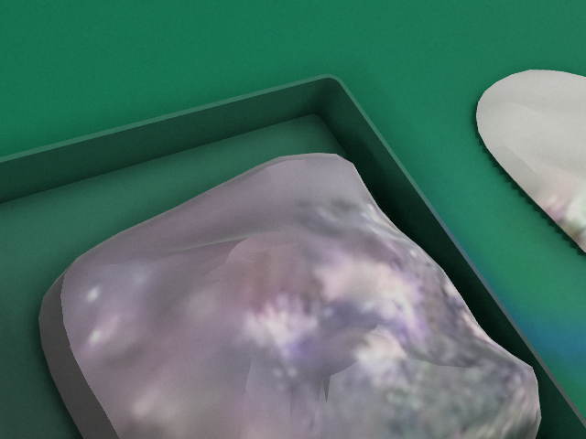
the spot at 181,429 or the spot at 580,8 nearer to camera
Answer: Pretty sure it's the spot at 181,429.
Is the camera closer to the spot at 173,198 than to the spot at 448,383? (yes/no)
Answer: No
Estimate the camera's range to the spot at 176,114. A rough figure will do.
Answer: I'd estimate 0.30 m.
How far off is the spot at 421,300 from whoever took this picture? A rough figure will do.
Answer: 0.25 m from the camera.
